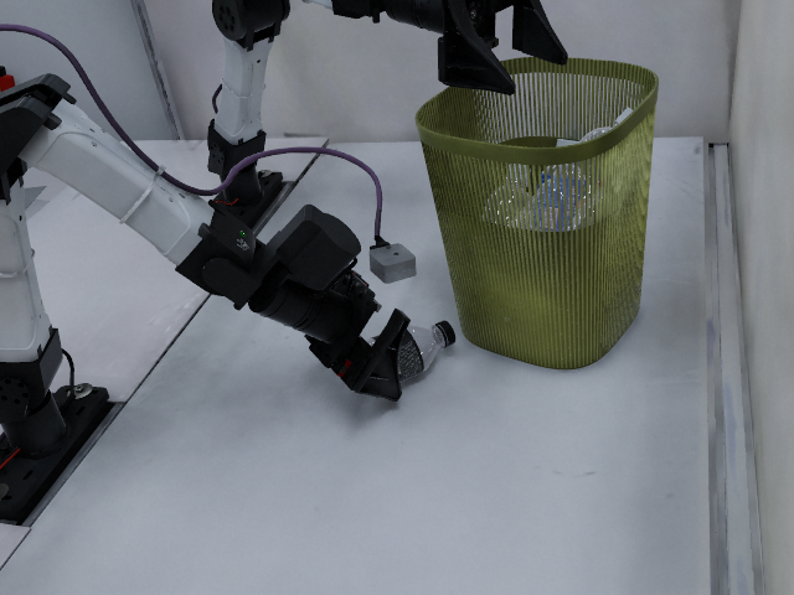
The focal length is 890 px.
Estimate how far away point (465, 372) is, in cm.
108.8
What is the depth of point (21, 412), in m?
0.972
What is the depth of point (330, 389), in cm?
109.5
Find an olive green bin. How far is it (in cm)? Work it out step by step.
Position in the image: (563, 308)
Edges: (434, 202), (646, 220)
Apparent span = √((646 − 434)² + (220 − 202)²) = 213 px
Real span ≈ 24.8 cm
Distance = focal length × real span ÷ apparent span = 890 × 24.8 ÷ 213 = 103.6 cm
